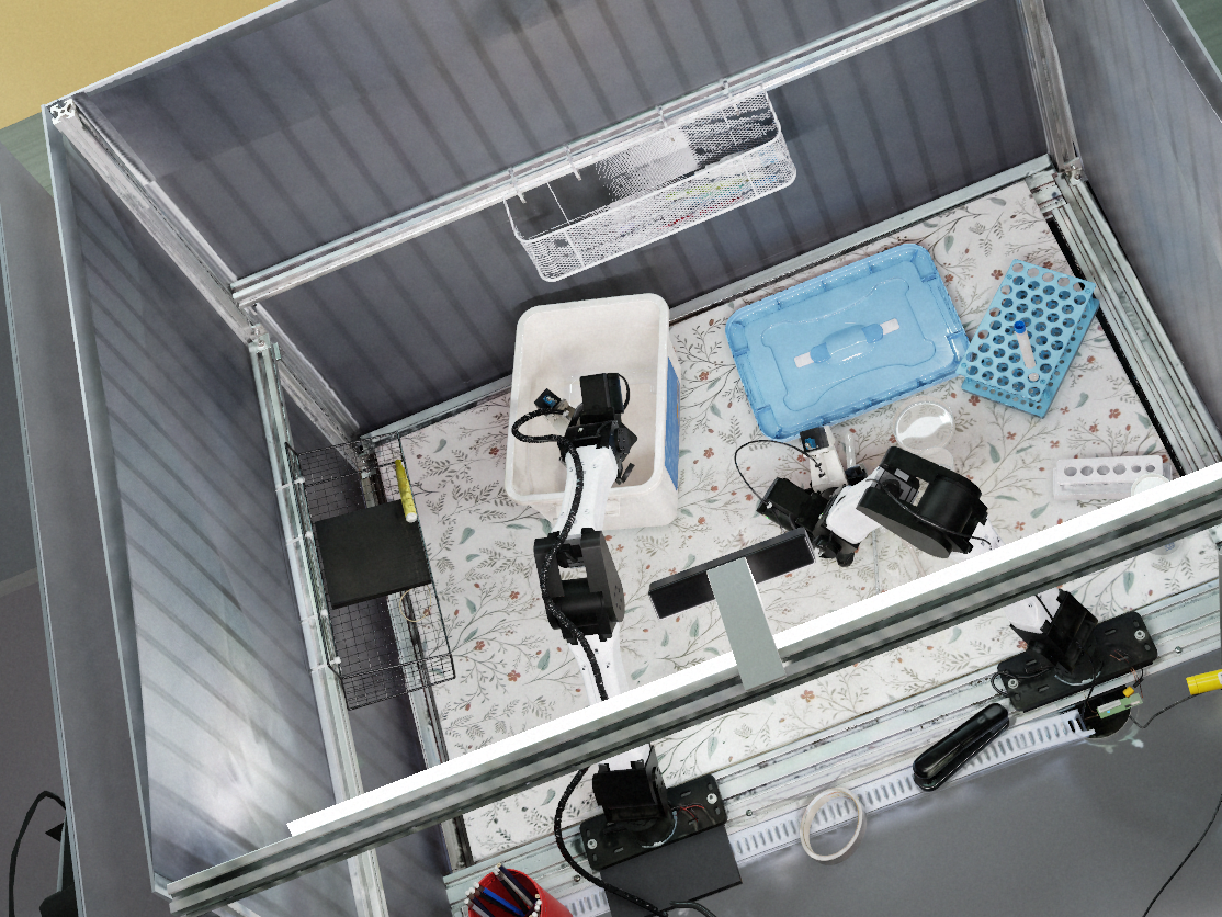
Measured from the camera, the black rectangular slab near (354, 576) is 290 cm away.
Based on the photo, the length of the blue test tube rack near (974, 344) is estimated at 21 cm.
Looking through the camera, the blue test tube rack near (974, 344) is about 305 cm away.
